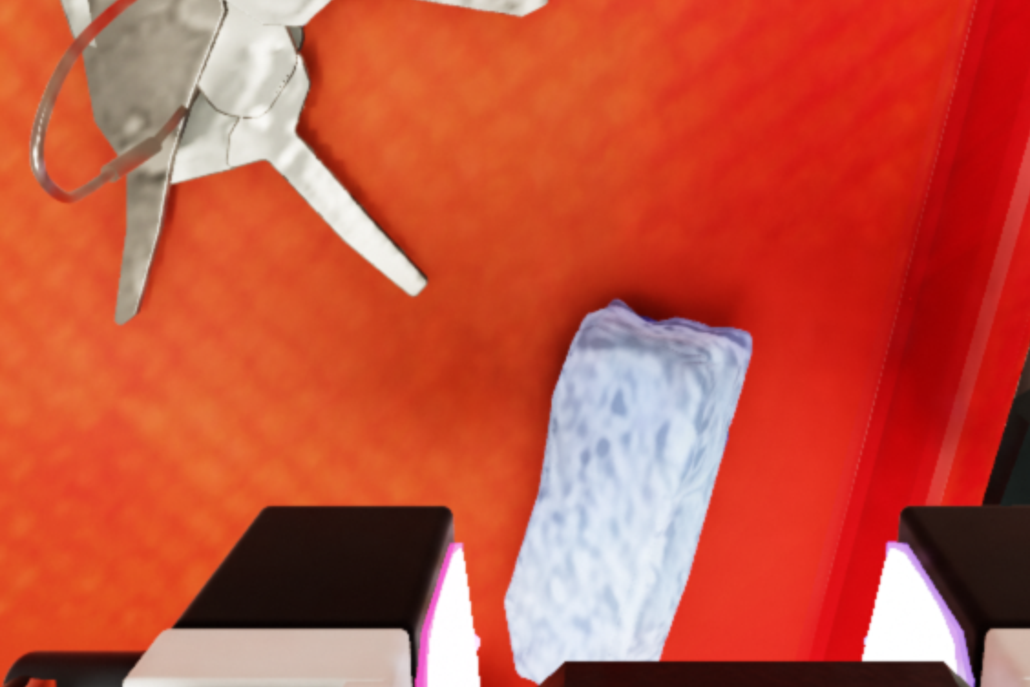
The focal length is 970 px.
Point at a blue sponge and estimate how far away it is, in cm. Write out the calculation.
Pixel: (599, 497)
Opposite edges: (540, 479), (702, 523)
Size in the image = √((702 − 540)² + (523 − 479)²) = 168 px
Physical size ≈ 3.0 cm
Distance = focal length × physical size / size in the image = 970 × 3.0 / 168 = 17.3 cm
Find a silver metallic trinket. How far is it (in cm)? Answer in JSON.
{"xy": [241, 94], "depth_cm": 15.8}
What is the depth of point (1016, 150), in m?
0.162
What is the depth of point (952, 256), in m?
0.175
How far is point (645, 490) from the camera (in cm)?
16.4
